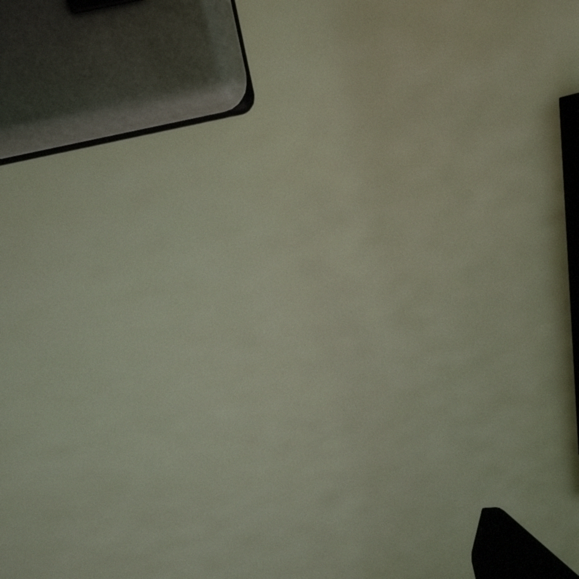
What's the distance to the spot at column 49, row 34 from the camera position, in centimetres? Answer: 58.2cm
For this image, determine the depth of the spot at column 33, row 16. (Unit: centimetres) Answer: 57.5cm
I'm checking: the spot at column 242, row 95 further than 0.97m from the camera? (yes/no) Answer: no
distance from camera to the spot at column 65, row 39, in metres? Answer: 0.585m
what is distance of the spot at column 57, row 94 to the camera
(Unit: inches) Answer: 23.7in
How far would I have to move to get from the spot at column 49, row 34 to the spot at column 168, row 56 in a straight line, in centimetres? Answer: 14.1cm
